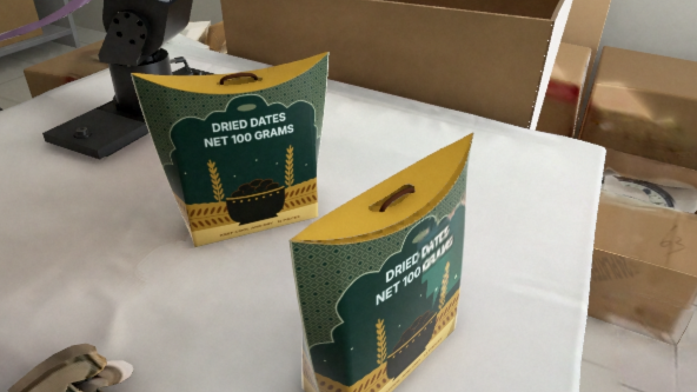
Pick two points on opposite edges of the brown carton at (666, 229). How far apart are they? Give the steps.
Physical size ≈ 44.7 cm
Opposite edges: (640, 334), (683, 167)
Apparent size = √((683 − 640)² + (334 − 167)²) = 172 px
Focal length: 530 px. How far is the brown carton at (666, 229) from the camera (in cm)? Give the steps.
Depth = focal length × physical size / apparent size = 530 × 44.7 / 172 = 137.7 cm
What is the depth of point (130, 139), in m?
0.559
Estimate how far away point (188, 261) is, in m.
0.423
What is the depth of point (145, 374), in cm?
33.7
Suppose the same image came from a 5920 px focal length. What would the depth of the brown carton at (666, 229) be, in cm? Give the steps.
Depth = focal length × physical size / apparent size = 5920 × 44.7 / 172 = 1538.5 cm
